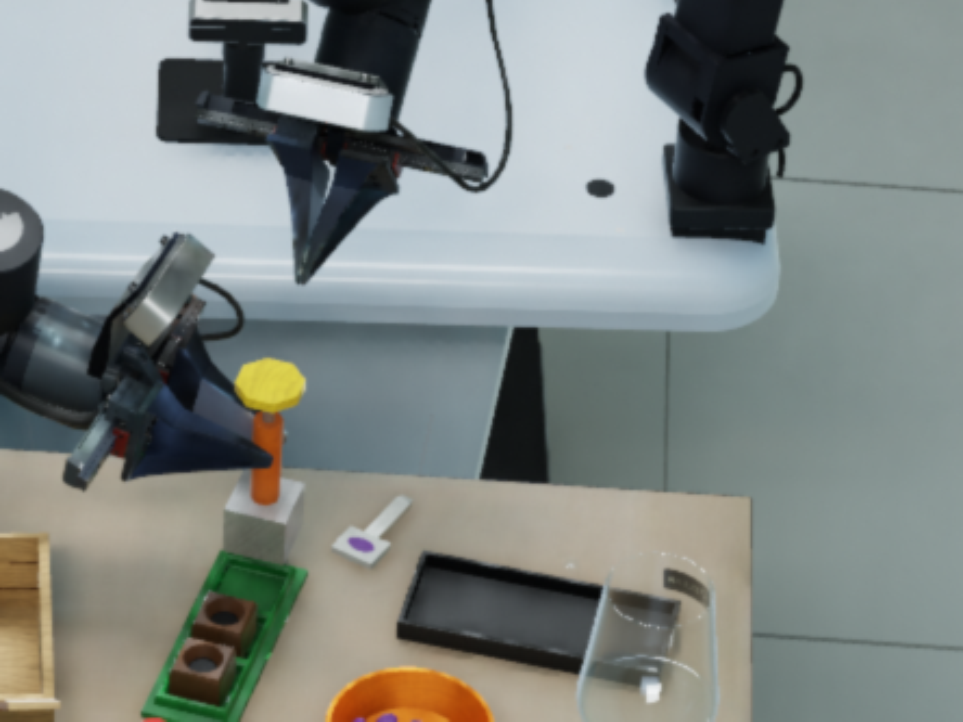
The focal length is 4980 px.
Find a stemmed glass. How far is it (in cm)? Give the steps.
Pixel: (649, 658)
Endpoints: (589, 636), (715, 636)
Size in the image = 715 - 589 = 126 px
True size ≈ 6.7 cm
Distance = focal length × true size / size in the image = 4980 × 6.7 / 126 = 264.8 cm
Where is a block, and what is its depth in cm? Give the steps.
Pixel: (202, 679)
Endpoints: (173, 664), (234, 679)
Size in the image = √((234 - 173)² + (679 - 664)²) = 63 px
True size ≈ 3.7 cm
Distance = focal length × true size / size in the image = 4980 × 3.7 / 63 = 292.5 cm
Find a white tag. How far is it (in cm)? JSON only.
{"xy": [354, 540], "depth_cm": 295.2}
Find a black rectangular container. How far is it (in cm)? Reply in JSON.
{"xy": [452, 588], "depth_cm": 292.8}
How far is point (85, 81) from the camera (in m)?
3.29
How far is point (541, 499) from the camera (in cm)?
300.3
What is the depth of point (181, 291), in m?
2.79
